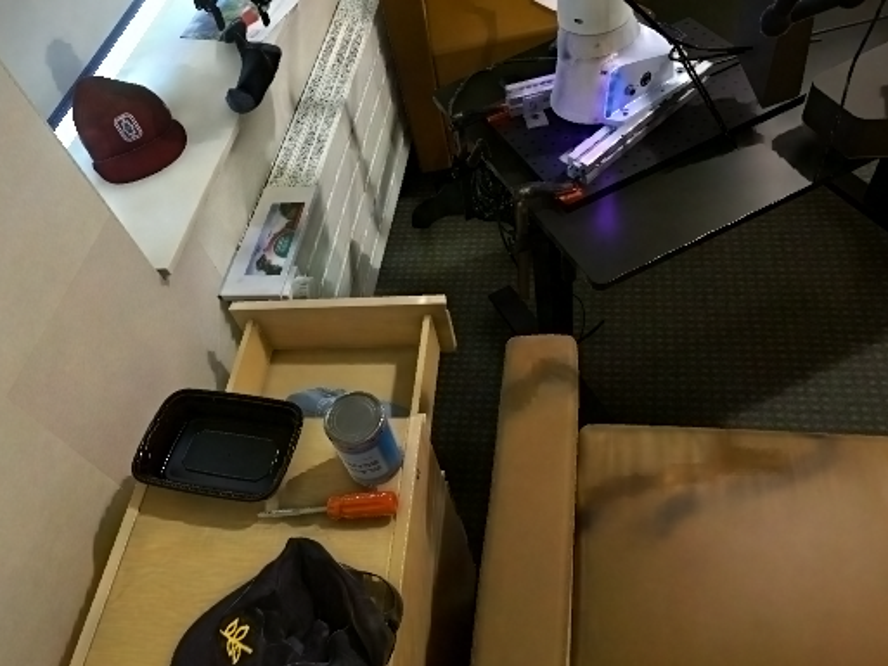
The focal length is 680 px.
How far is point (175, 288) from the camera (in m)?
1.18
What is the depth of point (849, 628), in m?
0.95
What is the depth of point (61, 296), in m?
0.93
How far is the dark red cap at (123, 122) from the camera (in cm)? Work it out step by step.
Actual size ~ 17.5 cm
Edges: (81, 143), (165, 103)
Size in the image = sqrt((165 - 81)**2 + (143 - 103)**2) = 93 px
Depth = focal length * actual size / size in the image = 680 * 17.5 / 93 = 128.0 cm
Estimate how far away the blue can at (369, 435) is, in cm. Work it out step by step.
Actual size ~ 7.2 cm
Edges: (337, 452), (391, 425)
Size in the image = sqrt((391 - 337)**2 + (452 - 425)**2) = 60 px
Depth = focal length * actual size / size in the image = 680 * 7.2 / 60 = 81.6 cm
